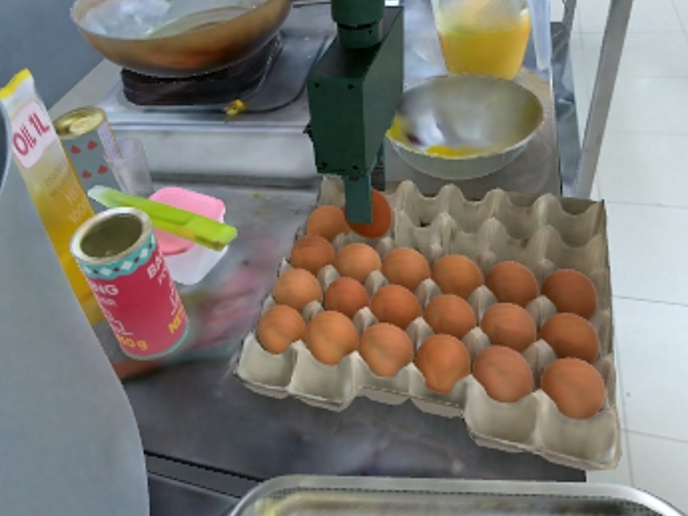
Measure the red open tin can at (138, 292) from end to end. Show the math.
Real size ≈ 15.4 cm
Edges: (98, 213), (168, 352)
Size in the image = √((168 - 98)² + (352 - 213)²) = 156 px
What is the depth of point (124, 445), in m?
0.30
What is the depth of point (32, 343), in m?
0.21
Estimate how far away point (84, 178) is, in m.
0.73
